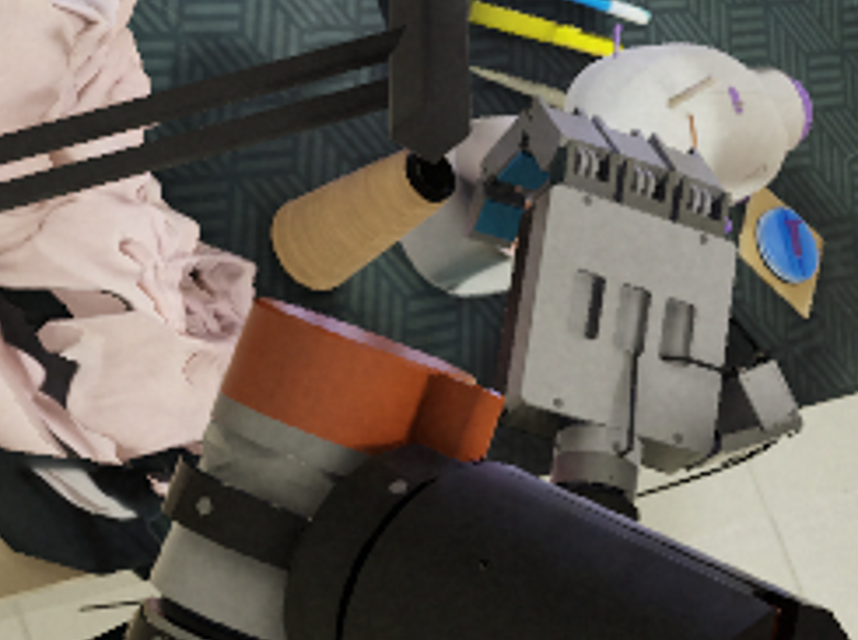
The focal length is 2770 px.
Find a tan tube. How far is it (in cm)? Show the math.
Position in the image: (386, 208)
Edge pixels: (280, 260), (454, 173)
Size in the image = sqrt((454 - 280)^2 + (260 - 173)^2) = 195 px
Actual size: about 11.1 cm
Distance = focal length * actual size / size in the image = 2770 * 11.1 / 195 = 157.7 cm
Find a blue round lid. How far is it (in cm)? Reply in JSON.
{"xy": [786, 271], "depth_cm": 185.0}
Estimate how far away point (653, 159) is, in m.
1.368
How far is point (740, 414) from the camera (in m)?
1.332
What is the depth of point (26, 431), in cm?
131.1
